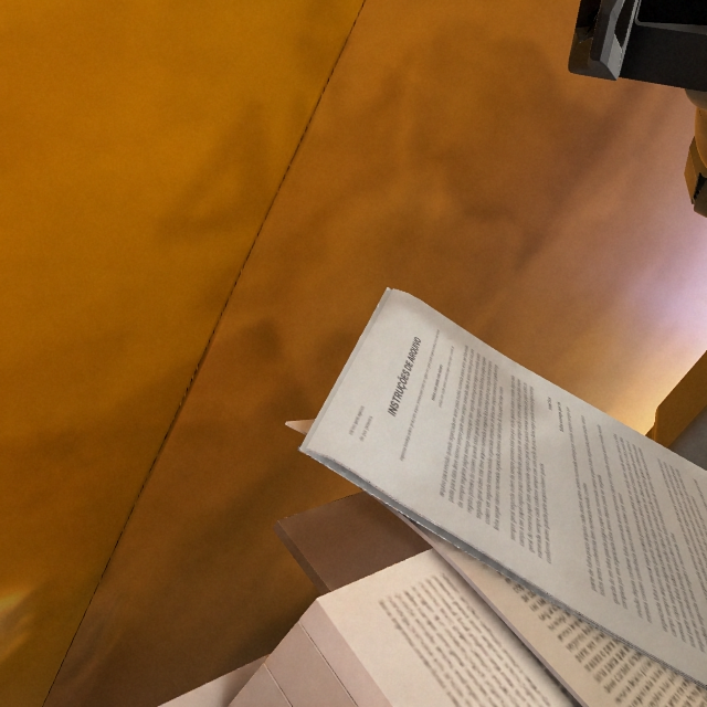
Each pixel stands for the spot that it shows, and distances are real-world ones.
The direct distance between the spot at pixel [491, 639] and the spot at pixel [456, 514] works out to 50 mm.
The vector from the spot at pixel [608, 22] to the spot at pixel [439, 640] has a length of 205 mm.
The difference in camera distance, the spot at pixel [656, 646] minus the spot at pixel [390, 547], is -106 mm.
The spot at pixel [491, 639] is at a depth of 247 mm.
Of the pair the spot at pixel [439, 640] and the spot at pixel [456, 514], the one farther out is the spot at pixel [456, 514].
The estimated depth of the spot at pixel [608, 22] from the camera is 201 mm.
